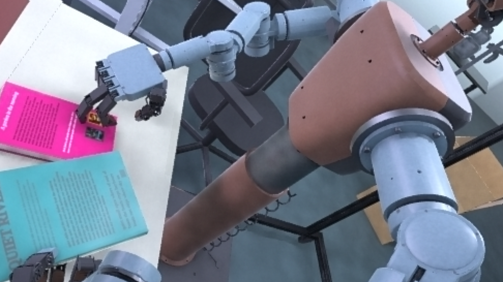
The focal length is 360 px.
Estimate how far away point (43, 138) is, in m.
0.727
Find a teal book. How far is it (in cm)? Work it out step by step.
Location: (105, 199)
Endpoints: (39, 164), (71, 261)
Size in the image = √((71 − 39)² + (261 − 164)²) = 102 px
True size ≈ 17.2 cm
Distance from the camera = focal length × true size / size in the image = 360 × 17.2 / 102 = 60.7 cm
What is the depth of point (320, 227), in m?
1.981
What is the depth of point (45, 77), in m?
0.837
